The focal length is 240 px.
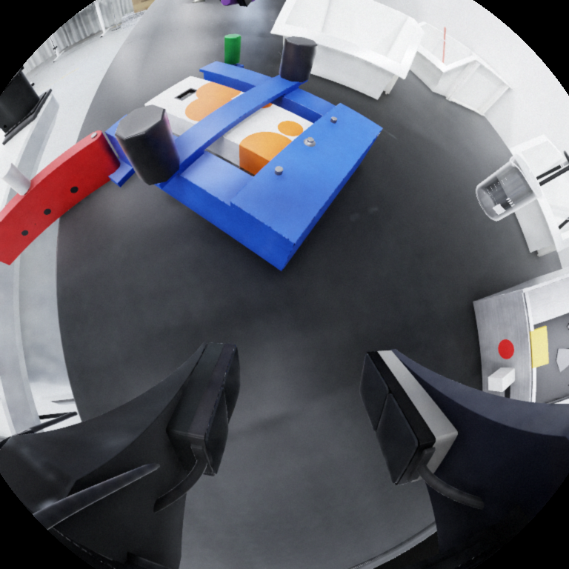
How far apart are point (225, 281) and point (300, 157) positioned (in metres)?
0.08

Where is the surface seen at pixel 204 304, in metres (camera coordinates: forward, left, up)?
(0.132, 0.047, -0.012)

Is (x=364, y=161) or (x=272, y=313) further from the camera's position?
(x=364, y=161)

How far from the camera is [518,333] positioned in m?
0.11

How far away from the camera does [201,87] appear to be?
125 millimetres

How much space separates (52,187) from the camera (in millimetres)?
100

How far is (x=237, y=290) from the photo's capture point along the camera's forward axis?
137 millimetres

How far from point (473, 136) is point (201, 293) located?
0.45 m

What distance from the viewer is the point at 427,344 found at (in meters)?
0.15

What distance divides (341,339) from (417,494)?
0.537ft

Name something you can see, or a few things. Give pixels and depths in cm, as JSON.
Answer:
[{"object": "clear beaker", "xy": [510, 190], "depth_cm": 14.7}, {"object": "green cylinder", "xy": [232, 41], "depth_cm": 11.5}]

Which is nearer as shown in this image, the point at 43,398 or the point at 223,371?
the point at 223,371

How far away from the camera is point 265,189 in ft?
0.34

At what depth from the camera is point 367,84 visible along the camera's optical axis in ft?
0.63

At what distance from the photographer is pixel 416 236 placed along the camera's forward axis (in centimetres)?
16.6

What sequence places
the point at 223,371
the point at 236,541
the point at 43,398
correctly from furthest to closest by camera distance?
the point at 43,398, the point at 236,541, the point at 223,371

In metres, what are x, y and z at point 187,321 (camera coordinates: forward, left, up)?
(0.129, 0.057, -0.021)

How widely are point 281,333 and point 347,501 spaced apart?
13.7 centimetres
